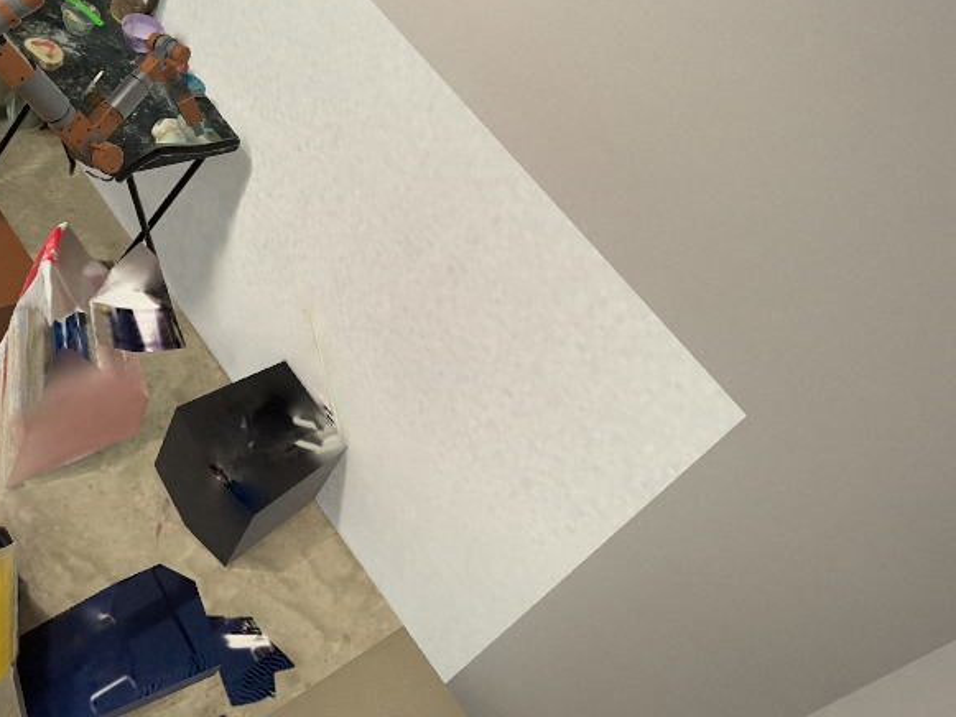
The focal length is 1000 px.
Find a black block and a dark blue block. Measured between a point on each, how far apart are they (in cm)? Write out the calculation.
Black block: pixel (208, 472), depth ~ 261.4 cm
Dark blue block: pixel (106, 632), depth ~ 246.7 cm
Offset across the image ~ 43.2 cm
Depth offset = 261.4 - 246.7 = 14.7 cm
Straight-line distance = sqrt(offset across the image**2 + depth offset**2) = sqrt(43.2**2 + 14.7**2) = 45.6 cm
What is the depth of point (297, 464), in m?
2.718
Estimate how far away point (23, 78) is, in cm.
193.2
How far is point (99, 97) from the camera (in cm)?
255.7
